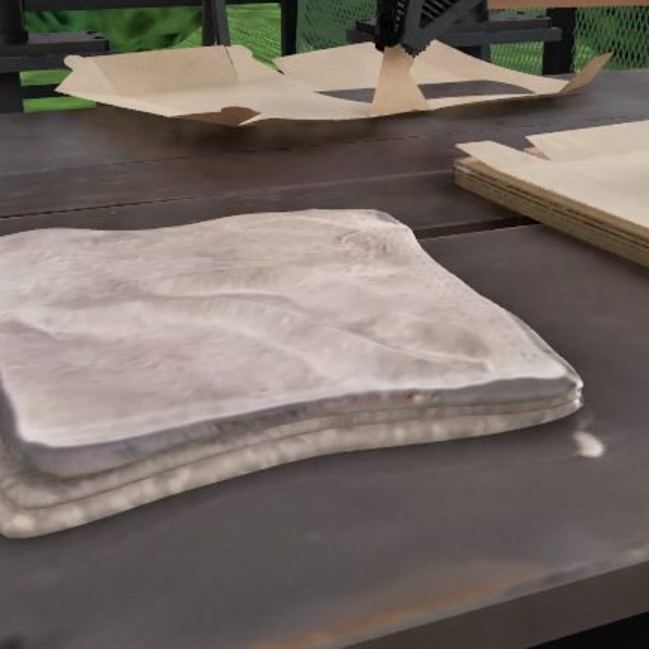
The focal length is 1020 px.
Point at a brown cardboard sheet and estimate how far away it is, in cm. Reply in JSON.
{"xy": [169, 74], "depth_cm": 82.1}
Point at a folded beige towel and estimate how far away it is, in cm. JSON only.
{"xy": [162, 394], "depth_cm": 28.9}
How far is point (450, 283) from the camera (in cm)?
37.3
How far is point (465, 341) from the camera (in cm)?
32.4
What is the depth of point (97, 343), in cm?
32.1
